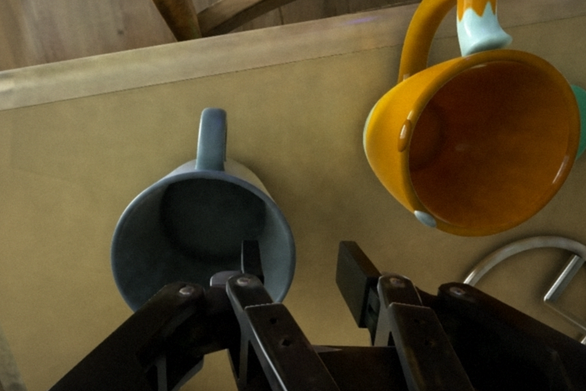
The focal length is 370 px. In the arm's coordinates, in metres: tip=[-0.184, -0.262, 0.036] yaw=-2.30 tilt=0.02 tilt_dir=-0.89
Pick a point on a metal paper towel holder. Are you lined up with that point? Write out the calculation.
Metal paper towel holder: at (553, 293)
Going straight down, the gripper lands at: (293, 251)
Offset right in the picture ~ 0.222 m
Offset up in the picture ~ -0.065 m
Picture right, in the arm's axes = (cos(yaw), sin(yaw)) = (cos(-2.30), sin(-2.30)) = (-0.666, -0.746)
Picture up, in the arm's axes = (-sin(yaw), cos(yaw)) = (0.746, -0.666)
Move = offset right * picture right + offset up * picture up = 0.222 * (-0.666, -0.746) + (-0.065) * (0.746, -0.666) = (-0.196, -0.122) m
New position = tip + move = (-0.184, -0.262) + (-0.196, -0.122) = (-0.380, -0.384) m
Length of the move = sqrt((-0.196)**2 + (-0.122)**2) = 0.231 m
Lined up (within 0.02 m)? 0.231 >= 0.02, so no
